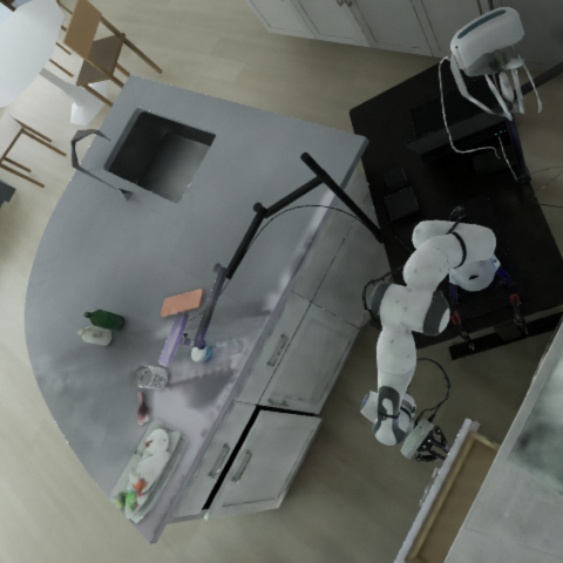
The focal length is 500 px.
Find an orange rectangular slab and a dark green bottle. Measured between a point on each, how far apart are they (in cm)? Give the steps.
Orange rectangular slab: at (176, 304), depth ≈ 224.1 cm
Dark green bottle: at (114, 324), depth ≈ 231.9 cm
Difference across the image ≈ 32.2 cm
Depth difference = 231.9 − 224.1 = 7.8 cm
Straight-line distance = √(difference across the image² + depth difference²) = √(32.2² + 7.8²) = 33.1 cm
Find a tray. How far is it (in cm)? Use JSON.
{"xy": [146, 508], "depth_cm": 200.2}
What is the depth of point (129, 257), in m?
2.50
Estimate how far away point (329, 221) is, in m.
2.11
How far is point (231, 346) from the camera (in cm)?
205.0
